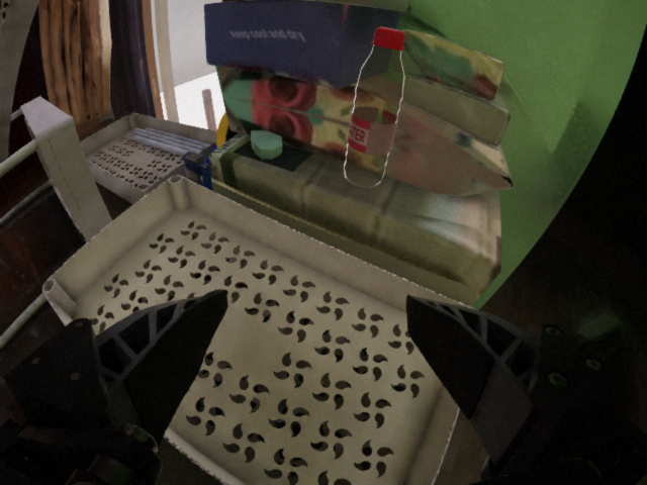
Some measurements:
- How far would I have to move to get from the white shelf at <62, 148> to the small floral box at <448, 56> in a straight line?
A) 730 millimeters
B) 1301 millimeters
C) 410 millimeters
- C) 410 millimeters
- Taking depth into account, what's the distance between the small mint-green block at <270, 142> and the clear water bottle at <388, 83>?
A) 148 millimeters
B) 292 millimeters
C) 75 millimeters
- A) 148 millimeters
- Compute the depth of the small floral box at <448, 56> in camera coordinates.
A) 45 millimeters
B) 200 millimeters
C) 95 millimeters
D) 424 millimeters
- B) 200 millimeters
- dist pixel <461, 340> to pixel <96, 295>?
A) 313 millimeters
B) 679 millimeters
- A) 313 millimeters
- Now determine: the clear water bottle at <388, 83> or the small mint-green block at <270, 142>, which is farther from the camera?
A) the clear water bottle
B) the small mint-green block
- B) the small mint-green block
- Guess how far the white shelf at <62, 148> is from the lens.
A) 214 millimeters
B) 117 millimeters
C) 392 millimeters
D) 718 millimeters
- A) 214 millimeters
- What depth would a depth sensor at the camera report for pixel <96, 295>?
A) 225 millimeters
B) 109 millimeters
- A) 225 millimeters
